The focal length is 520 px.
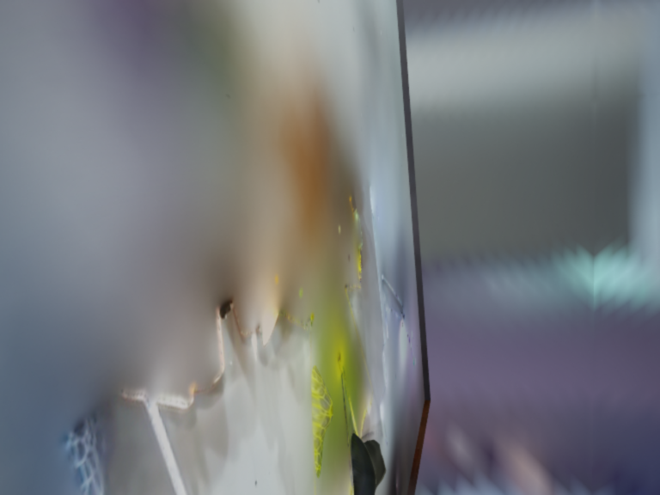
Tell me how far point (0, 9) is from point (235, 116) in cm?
24.9

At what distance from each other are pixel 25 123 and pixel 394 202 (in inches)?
44.98

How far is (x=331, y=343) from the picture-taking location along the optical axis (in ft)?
2.486

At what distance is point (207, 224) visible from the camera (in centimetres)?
43.1

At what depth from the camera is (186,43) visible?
0.412 m

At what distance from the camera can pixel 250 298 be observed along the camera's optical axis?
504 millimetres

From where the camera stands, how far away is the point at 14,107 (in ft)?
0.841

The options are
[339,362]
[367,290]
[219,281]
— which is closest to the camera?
[219,281]

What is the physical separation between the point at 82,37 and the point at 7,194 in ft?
0.365

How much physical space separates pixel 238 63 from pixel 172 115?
14.0 centimetres

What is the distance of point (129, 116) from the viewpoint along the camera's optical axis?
340mm

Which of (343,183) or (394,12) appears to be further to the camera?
(394,12)

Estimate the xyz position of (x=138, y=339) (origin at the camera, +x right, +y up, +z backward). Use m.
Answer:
(-0.126, -0.060, -0.341)

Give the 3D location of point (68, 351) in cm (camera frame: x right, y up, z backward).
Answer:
(-14.3, -5.7, -28.3)

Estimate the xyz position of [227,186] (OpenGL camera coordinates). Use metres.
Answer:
(-0.093, 0.055, -0.467)

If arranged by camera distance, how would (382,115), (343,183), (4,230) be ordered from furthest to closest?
(382,115) → (343,183) → (4,230)

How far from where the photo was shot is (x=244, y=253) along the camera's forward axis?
1.625 feet

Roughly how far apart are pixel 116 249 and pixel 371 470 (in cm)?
67.9

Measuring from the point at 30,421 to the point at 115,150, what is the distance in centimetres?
16.3

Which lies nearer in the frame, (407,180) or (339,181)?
(339,181)

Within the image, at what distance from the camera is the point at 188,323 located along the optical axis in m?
0.398

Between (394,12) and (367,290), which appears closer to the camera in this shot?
(367,290)

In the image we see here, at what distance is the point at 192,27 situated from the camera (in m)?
0.421
